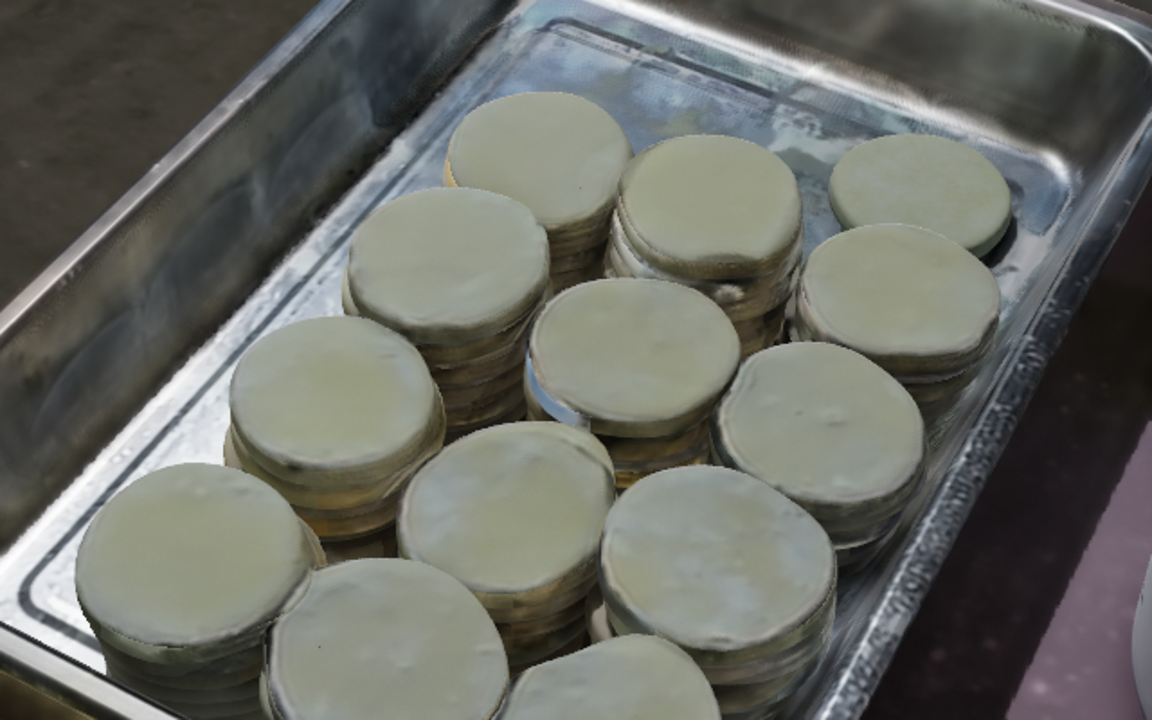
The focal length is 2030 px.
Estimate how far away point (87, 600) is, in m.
0.620
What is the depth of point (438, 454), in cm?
68.0
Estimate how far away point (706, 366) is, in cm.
70.1
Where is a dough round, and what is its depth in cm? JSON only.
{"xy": [899, 287], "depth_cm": 73.7}
